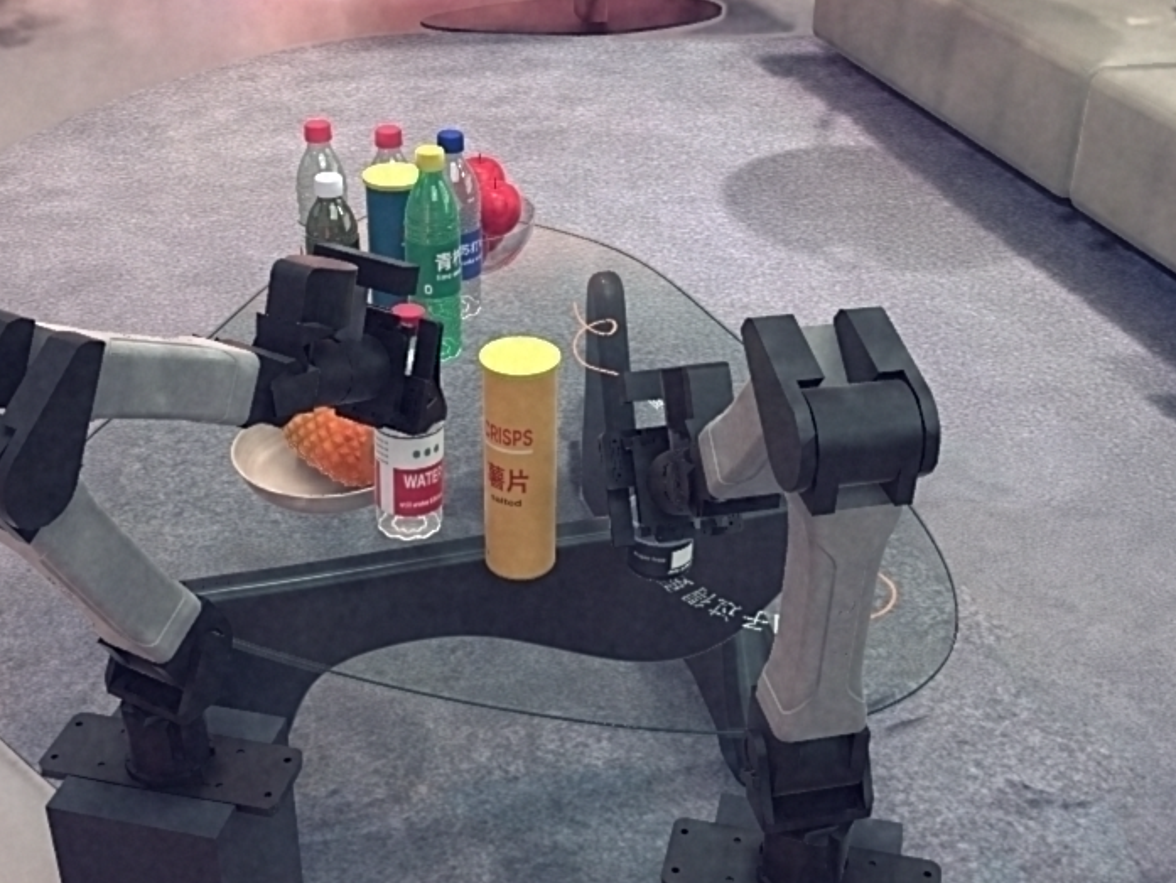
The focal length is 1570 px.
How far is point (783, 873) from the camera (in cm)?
111.6
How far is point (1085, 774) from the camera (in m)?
1.79
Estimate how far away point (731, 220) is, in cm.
316.0
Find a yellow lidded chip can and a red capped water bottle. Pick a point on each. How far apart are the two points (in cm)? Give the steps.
Yellow lidded chip can: pixel (513, 498), depth ≈ 141.1 cm
Red capped water bottle: pixel (419, 510), depth ≈ 144.0 cm
Offset in the image plane ≈ 8.8 cm
Depth offset = 144.0 - 141.1 = 2.9 cm
Straight-line distance = √(offset in the image plane² + depth offset²) = √(8.8² + 2.9²) = 9.3 cm
